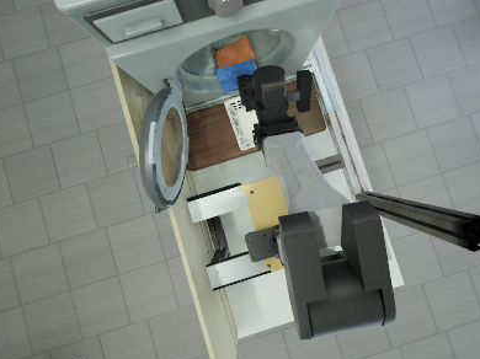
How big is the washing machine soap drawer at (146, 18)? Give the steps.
Physical size ≈ 10.1 cm
Edges: (102, 31), (178, 9)
Apparent size = √((178 - 102)² + (31 - 9)²) = 79 px
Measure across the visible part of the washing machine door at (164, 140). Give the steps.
Physical size ≈ 23.0 cm
Edges: (164, 88), (164, 210)
Apparent size = 210 - 88 = 122 px
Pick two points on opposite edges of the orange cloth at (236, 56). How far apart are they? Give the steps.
Physical size ≈ 9.8 cm
Edges: (215, 64), (252, 51)
Apparent size = √((252 - 215)² + (64 - 51)²) = 39 px
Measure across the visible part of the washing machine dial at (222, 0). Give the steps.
Physical size ≈ 4.4 cm
Edges: (208, 0), (242, 0)
Apparent size = 242 - 208 = 34 px
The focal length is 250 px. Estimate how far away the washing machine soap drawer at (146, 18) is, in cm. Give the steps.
Depth = focal length × physical size / apparent size = 250 × 10.1 / 79 = 32.0 cm
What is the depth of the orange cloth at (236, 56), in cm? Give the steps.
Depth = focal length × physical size / apparent size = 250 × 9.8 / 39 = 62.8 cm
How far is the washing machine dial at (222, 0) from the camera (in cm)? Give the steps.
Depth = focal length × physical size / apparent size = 250 × 4.4 / 34 = 32.4 cm
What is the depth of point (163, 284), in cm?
155.4
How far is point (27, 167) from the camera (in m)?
1.60
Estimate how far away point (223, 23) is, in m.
0.38
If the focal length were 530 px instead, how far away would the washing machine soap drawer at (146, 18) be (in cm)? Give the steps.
Depth = focal length × physical size / apparent size = 530 × 10.1 / 79 = 67.8 cm
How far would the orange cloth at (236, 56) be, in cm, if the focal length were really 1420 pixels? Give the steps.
Depth = focal length × physical size / apparent size = 1420 × 9.8 / 39 = 356.8 cm
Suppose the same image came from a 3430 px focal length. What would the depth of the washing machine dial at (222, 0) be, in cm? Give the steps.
Depth = focal length × physical size / apparent size = 3430 × 4.4 / 34 = 443.9 cm
